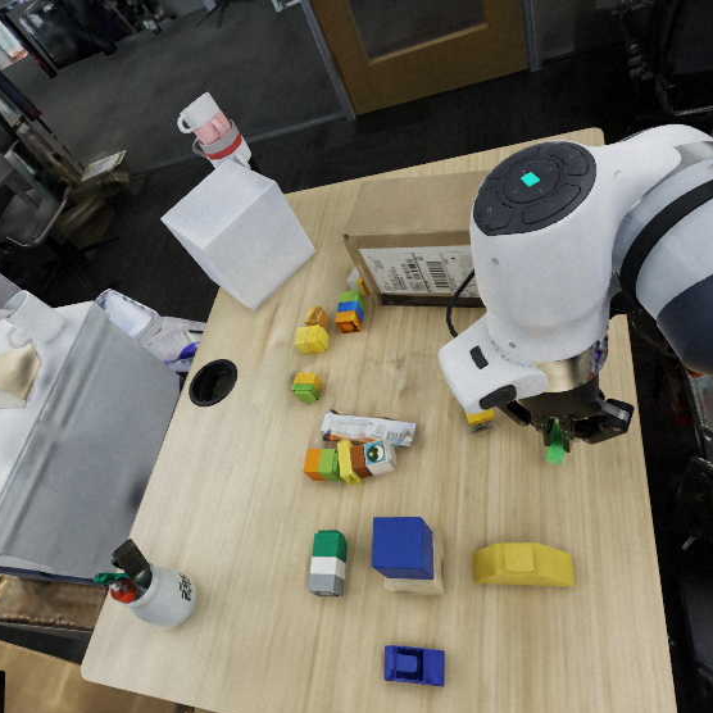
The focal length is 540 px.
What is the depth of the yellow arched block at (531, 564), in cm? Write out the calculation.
Real span ≈ 10.0 cm
Endpoints: (473, 564), (571, 564)
Span in the image = 571 - 473 = 98 px
Distance from the camera = focal length · real span / span in the image = 540 · 10.0 / 98 = 55.1 cm
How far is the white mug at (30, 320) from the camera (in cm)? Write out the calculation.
Real span ≈ 10.3 cm
Endpoints: (12, 347), (43, 302)
Span in the image = √((43 - 12)² + (347 - 302)²) = 55 px
Distance from the camera = focal length · real span / span in the image = 540 · 10.3 / 55 = 101.1 cm
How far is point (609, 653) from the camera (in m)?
0.506
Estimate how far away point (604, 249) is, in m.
0.322
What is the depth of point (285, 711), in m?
0.587
